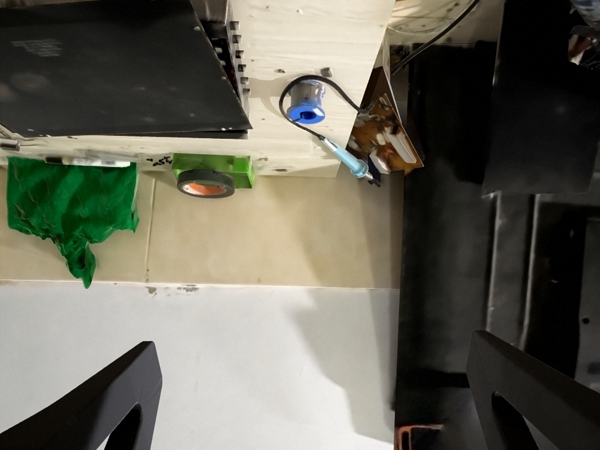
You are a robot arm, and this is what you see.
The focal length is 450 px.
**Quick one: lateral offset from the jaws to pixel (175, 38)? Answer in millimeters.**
left by 115

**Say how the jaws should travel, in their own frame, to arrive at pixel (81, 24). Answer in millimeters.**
left by 195, up by 61 and forward by 354

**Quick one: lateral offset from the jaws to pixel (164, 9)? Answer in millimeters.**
left by 115

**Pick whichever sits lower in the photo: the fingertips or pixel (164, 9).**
the fingertips

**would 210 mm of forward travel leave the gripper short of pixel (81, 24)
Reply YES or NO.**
YES

